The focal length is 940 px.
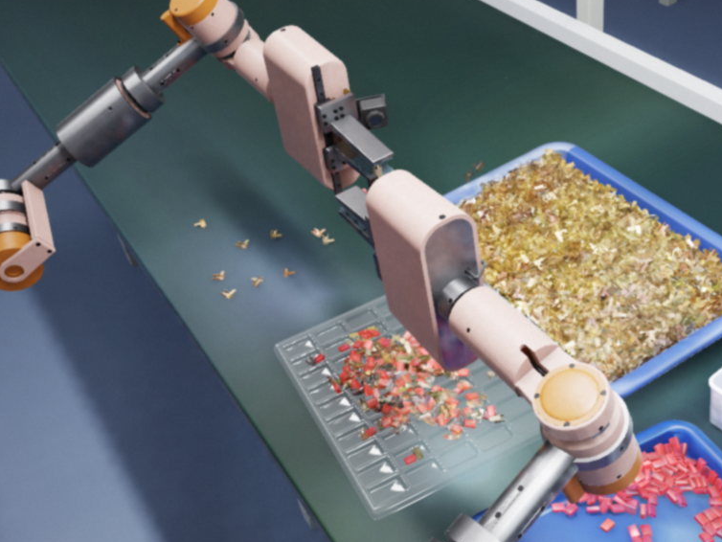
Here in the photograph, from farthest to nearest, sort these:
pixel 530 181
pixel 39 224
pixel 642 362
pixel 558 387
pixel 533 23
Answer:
pixel 533 23
pixel 530 181
pixel 39 224
pixel 642 362
pixel 558 387

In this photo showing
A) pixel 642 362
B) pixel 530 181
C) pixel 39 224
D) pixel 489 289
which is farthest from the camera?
pixel 530 181

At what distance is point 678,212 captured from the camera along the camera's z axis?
1.080 meters

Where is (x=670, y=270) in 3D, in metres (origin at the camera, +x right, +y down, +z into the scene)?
(0.334, 0.000, 1.015)

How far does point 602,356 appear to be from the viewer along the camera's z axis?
0.947 m

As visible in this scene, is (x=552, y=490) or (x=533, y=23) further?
(x=533, y=23)

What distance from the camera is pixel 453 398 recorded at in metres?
0.962

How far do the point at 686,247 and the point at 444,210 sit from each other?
18.89 inches

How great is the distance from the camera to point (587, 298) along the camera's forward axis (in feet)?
3.225

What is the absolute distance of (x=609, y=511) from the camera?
0.834 metres

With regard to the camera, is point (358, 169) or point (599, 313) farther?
point (599, 313)

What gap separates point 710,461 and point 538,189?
1.381 ft

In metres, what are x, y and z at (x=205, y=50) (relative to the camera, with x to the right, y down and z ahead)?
(-0.168, -0.238, 1.018)

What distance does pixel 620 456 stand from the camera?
2.015 feet

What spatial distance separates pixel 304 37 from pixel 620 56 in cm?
64.6

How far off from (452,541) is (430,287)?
7.07 inches

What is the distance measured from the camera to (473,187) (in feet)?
3.865

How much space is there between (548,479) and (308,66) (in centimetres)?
44.1

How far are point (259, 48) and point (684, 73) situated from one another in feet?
2.073

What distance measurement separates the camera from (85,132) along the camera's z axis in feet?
3.365

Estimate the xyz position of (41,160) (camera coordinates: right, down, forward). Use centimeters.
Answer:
(-35.9, -12.4, 105.5)

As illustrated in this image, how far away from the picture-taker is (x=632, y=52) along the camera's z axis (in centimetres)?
136.5

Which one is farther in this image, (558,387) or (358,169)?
(358,169)
